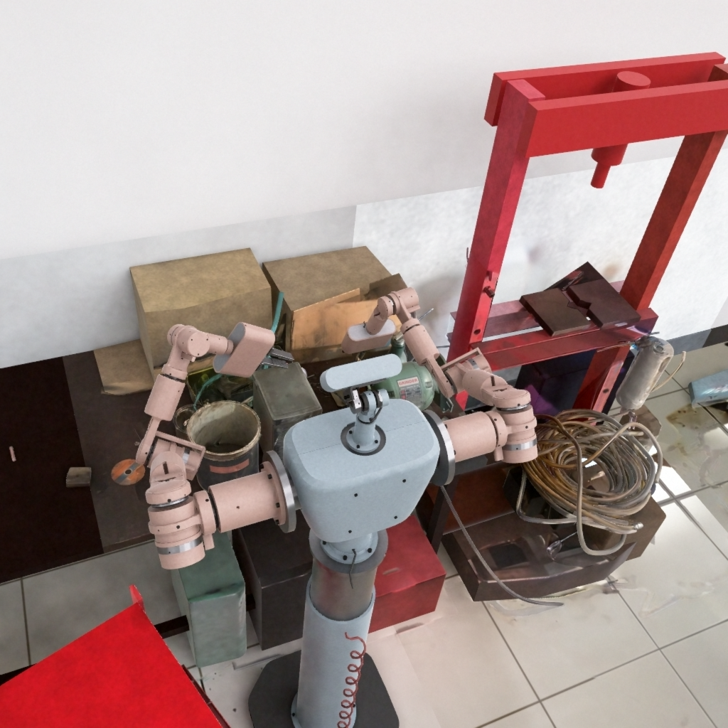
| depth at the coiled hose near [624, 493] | 2.6 m |
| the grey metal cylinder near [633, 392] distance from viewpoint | 2.8 m |
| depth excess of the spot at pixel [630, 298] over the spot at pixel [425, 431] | 1.2 m |
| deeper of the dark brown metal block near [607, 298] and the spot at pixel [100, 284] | the dark brown metal block near [607, 298] |
